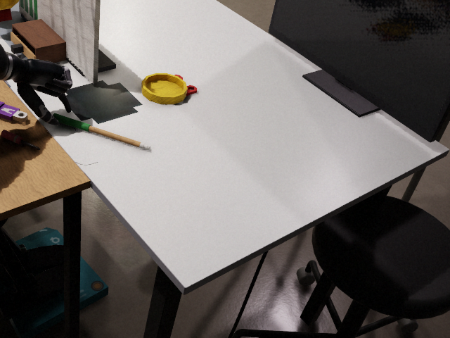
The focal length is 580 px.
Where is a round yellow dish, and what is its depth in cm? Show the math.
Pixel: (152, 87)
Endpoints: (141, 89), (196, 89)
Apparent size = 196 - 141 = 55 px
Physical size ≈ 13.5 cm
Depth = focal length × physical size / apparent size = 580 × 13.5 / 55 = 142.4 cm
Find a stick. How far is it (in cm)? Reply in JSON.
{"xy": [133, 142], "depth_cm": 117.9}
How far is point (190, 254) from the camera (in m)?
0.978
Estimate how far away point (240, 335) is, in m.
1.657
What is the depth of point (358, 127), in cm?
134.4
